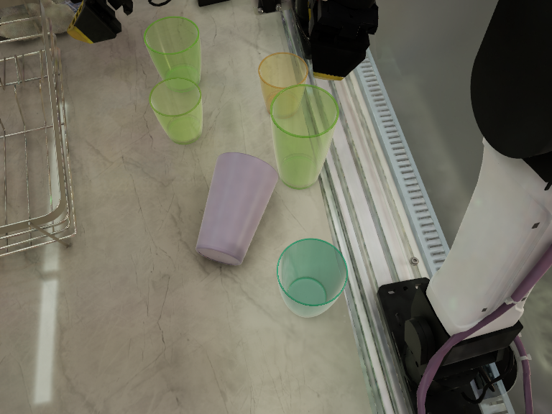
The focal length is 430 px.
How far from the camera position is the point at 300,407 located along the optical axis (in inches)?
19.41

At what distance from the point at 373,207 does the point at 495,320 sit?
297mm

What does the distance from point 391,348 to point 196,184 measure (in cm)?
34.6

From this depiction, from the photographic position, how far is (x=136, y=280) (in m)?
0.564

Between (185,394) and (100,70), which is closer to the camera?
(185,394)

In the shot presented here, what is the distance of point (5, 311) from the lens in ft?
1.784

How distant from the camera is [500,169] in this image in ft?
0.826

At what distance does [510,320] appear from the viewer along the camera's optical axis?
1.167 feet

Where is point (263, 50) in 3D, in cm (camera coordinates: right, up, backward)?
(-2.2, 27.6, -76.6)

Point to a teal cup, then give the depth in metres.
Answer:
[307,261], 0.531 metres

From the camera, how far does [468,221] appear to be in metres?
0.311

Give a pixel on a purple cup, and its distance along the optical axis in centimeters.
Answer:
[237,184], 54.2 centimeters

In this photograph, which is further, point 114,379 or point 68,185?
point 68,185

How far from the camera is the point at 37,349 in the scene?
52.2 cm

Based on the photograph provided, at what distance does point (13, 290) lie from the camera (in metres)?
0.557

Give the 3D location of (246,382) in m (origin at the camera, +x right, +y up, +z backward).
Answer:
(-0.035, -0.205, -0.505)

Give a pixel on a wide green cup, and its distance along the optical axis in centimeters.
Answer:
(182, 54), 63.9 centimeters

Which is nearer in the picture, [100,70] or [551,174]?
[551,174]

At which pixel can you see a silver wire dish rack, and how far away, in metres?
(57, 134), 0.541 metres

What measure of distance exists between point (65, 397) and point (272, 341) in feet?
0.804

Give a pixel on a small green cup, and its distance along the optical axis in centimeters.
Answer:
(183, 117), 60.0 centimeters

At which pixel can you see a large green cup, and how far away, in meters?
(297, 140), 0.508 meters

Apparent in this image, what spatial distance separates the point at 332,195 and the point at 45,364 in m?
0.433
